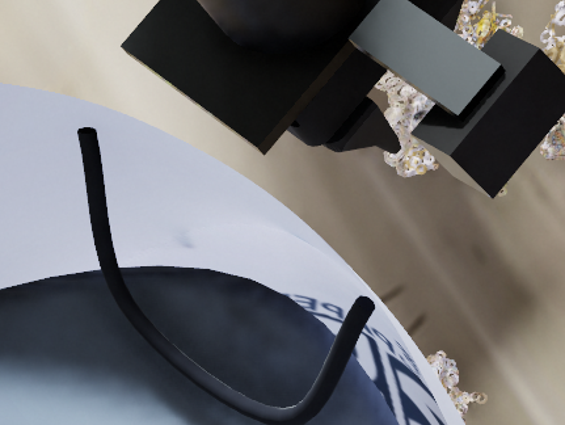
[INFO] closest to lens, point column 525, row 139 or point column 203, row 310: point column 203, row 310
[INFO] depth at point column 134, row 45: 1196 mm
[INFO] viewer distance to point column 521, row 143: 1131 mm
[INFO] proximity winner point column 350, row 22 vs point column 281, row 367: point column 281, row 367
[INFO] camera-to-point column 159, row 327 distance: 965 mm
[INFO] distance point column 134, row 45 to point column 159, row 327: 245 mm
[INFO] dist point column 521, row 143 to point column 281, row 367: 205 mm
